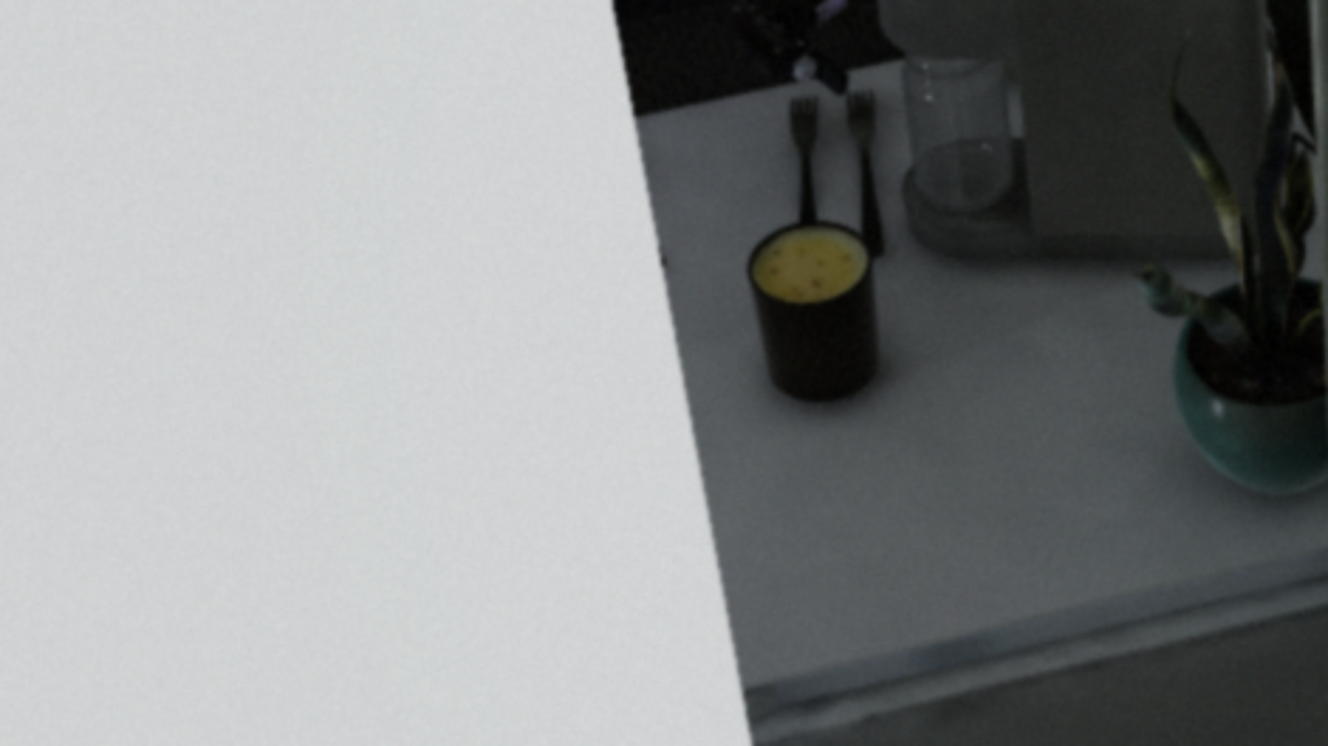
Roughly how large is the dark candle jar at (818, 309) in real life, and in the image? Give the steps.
Actual size ≈ 12.9 cm
Opposite edges: (801, 223), (837, 400)
Size in the image = √((837 - 801)² + (400 - 223)²) = 181 px
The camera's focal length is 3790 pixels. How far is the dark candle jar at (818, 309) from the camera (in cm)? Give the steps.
Distance from the camera = focal length × actual size / size in the image = 3790 × 12.9 / 181 = 270.1 cm
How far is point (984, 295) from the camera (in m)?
2.78
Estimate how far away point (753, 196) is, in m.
2.88
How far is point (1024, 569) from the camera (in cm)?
258.2
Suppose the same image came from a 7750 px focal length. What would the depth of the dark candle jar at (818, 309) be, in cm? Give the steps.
Distance from the camera = focal length × actual size / size in the image = 7750 × 12.9 / 181 = 552.3 cm
